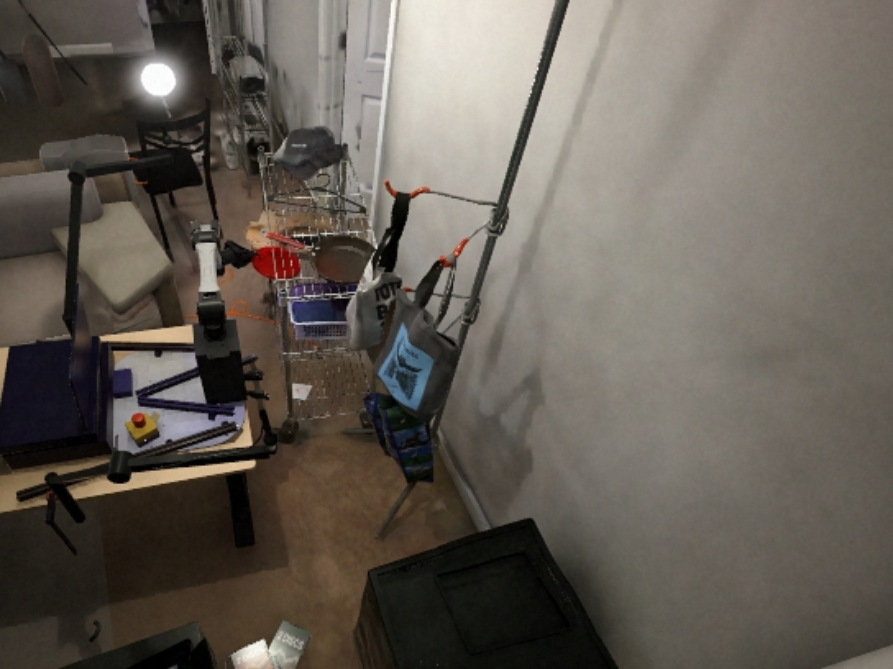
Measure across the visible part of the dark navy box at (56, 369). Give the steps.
Actual size ≈ 30.3 cm
Opposite edges: (5, 369), (101, 369)
Size in the image = 101 - 5 = 96 px
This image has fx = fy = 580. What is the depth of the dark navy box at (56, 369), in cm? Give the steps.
Distance = focal length × actual size / size in the image = 580 × 30.3 / 96 = 183.1 cm
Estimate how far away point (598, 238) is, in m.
1.500
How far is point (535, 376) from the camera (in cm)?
192.6
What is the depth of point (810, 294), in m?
1.033
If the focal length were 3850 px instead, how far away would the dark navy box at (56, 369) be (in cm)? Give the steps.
Distance = focal length × actual size / size in the image = 3850 × 30.3 / 96 = 1215.2 cm
